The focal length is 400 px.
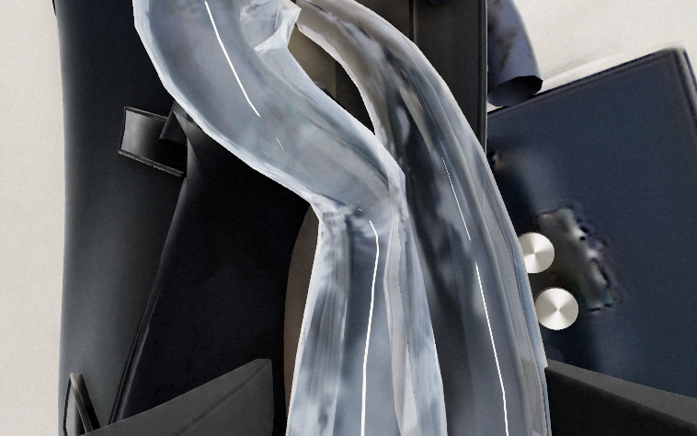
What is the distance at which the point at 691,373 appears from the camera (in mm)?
243

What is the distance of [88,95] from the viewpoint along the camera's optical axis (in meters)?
0.183

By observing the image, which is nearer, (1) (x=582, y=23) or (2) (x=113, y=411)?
(2) (x=113, y=411)

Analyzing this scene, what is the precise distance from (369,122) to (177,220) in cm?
6.7

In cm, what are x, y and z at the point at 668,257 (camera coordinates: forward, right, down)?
(24.8, 19.9, 2.4)

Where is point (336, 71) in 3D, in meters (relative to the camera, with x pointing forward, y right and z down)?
(0.113, -0.004, -0.041)

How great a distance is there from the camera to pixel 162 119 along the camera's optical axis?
145 millimetres

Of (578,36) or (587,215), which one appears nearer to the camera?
(587,215)

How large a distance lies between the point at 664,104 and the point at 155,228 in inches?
11.83

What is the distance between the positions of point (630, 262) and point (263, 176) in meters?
0.245

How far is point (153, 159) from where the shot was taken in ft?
0.469

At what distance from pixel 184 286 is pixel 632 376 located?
26.8cm

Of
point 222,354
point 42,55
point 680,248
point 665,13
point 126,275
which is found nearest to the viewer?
point 222,354

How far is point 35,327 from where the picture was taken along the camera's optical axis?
248 mm

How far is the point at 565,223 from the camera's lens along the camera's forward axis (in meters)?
0.255

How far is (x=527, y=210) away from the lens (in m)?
0.258

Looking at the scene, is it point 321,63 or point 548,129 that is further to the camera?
point 548,129

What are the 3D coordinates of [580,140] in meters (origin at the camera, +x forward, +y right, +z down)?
(0.256, 0.148, -0.050)

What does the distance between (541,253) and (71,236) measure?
24.1 centimetres

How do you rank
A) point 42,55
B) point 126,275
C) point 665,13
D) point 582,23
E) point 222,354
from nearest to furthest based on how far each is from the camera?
1. point 222,354
2. point 126,275
3. point 42,55
4. point 582,23
5. point 665,13

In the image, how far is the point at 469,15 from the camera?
86 mm

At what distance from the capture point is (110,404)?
0.380 feet

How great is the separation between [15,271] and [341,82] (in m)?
0.244
